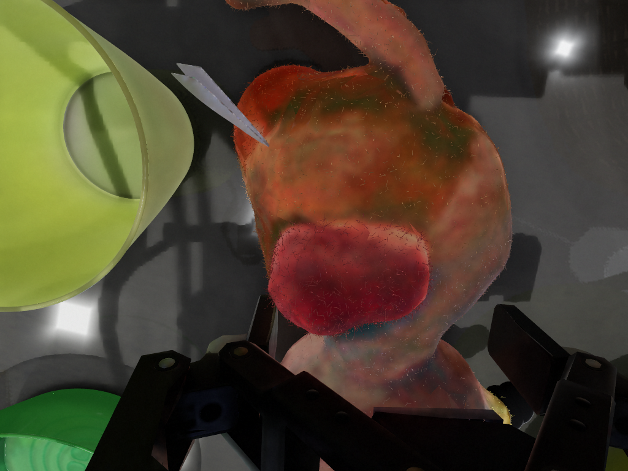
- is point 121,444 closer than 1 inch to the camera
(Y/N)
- N
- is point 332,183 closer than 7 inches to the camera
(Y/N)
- Y
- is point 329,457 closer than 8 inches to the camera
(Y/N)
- Y
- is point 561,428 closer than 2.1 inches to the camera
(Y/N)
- N
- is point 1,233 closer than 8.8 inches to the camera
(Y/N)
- Y
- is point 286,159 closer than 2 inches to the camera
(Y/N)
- N
